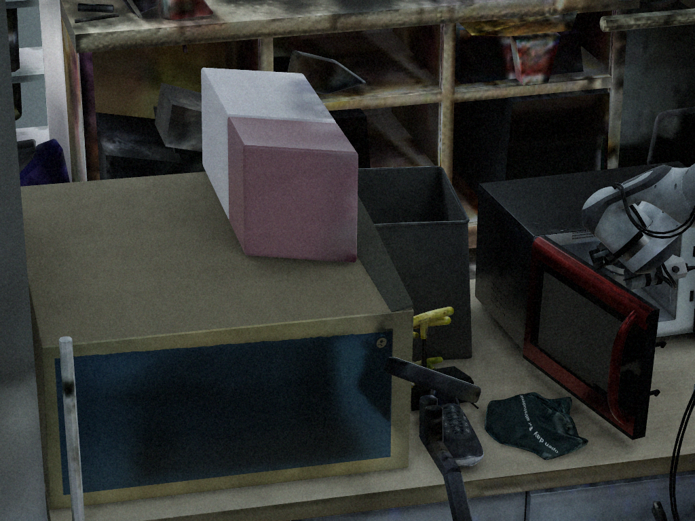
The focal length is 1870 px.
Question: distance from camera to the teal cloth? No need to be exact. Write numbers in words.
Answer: Three hundred fifty-two centimetres.

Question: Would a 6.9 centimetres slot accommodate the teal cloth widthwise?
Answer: Nope.

